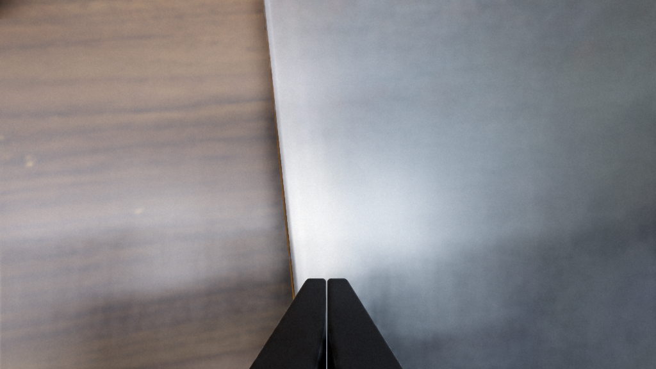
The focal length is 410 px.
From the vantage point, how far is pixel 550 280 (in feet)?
0.43

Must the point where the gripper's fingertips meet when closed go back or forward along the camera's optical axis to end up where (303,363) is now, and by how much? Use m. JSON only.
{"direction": "back", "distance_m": 0.028}

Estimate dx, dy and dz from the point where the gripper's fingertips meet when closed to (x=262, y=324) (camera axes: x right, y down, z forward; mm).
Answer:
(-21, 21, 45)

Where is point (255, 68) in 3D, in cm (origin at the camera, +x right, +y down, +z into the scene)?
(-2.4, -3.8, 13.3)

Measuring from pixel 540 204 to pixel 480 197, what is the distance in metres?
0.02

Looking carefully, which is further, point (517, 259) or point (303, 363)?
point (517, 259)

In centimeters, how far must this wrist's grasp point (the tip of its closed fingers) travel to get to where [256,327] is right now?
5.5

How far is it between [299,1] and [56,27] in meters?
0.07

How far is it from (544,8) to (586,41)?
18mm

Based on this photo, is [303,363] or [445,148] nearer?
[303,363]

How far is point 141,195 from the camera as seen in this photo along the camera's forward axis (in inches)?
5.00

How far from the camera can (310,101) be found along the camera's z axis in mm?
118

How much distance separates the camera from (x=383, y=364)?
61 mm

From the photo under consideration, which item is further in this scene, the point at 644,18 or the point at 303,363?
the point at 644,18

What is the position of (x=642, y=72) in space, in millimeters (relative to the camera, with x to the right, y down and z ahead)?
(106, -38, 138)

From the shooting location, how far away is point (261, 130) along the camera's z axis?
0.438 feet

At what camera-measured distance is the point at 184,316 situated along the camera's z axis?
0.13 m

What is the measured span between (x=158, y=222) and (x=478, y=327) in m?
0.10

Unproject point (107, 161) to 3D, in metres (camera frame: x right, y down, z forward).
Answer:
(-0.067, -0.007, 0.125)

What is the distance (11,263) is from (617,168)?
0.630ft

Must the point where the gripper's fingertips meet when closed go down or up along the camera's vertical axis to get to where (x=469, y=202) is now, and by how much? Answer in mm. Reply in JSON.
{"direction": "up", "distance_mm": 19}

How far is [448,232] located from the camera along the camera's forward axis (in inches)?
4.91

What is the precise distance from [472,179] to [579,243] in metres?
0.04

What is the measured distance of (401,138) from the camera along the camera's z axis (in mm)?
122

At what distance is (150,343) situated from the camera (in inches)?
5.02
